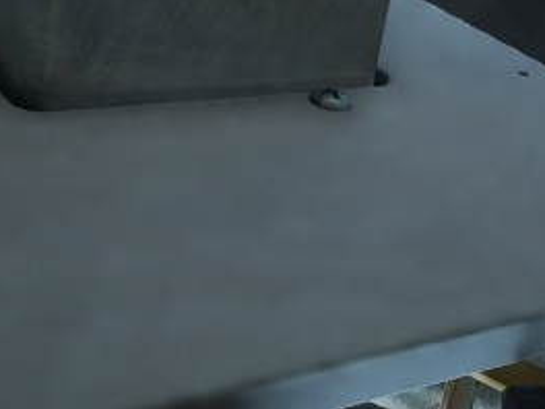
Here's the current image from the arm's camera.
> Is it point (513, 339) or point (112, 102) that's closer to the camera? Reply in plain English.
Point (513, 339) is nearer the lens.
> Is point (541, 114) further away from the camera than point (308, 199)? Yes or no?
Yes
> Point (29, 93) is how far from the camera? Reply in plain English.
The depth is 19.5 centimeters.
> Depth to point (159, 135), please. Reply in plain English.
Estimated at 19.3 centimeters.
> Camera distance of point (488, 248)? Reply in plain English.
I'd say 17.7 centimeters.
